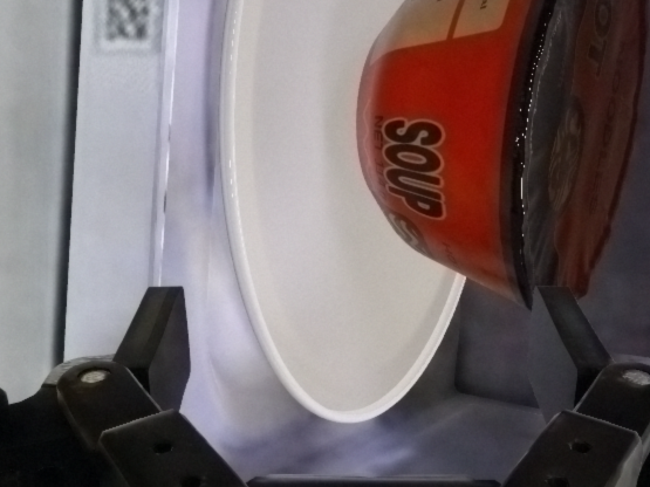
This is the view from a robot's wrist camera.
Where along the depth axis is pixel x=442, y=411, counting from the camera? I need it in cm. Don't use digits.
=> forty centimetres
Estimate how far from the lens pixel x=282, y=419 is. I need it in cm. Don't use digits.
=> thirty centimetres
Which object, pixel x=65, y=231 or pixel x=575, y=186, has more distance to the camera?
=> pixel x=575, y=186
